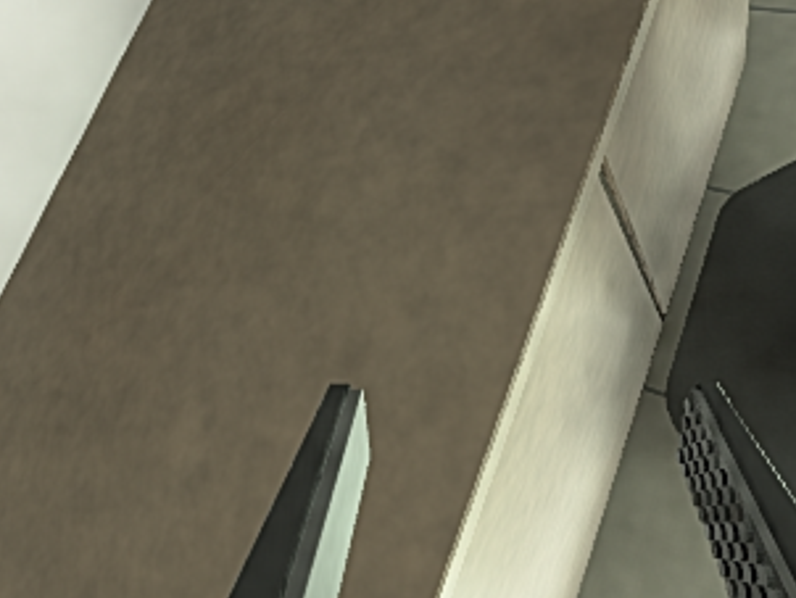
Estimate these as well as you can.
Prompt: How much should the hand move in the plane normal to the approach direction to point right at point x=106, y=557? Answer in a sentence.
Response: Shift 0.279 meters to the left and 0.293 meters down.

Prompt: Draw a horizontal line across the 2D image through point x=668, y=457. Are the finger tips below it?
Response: No.

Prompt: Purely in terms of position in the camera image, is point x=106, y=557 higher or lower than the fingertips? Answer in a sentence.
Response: In the camera image, point x=106, y=557 appears lower than the fingertips.

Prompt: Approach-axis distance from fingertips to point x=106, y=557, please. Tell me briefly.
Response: 0.181 meters along the approach axis.

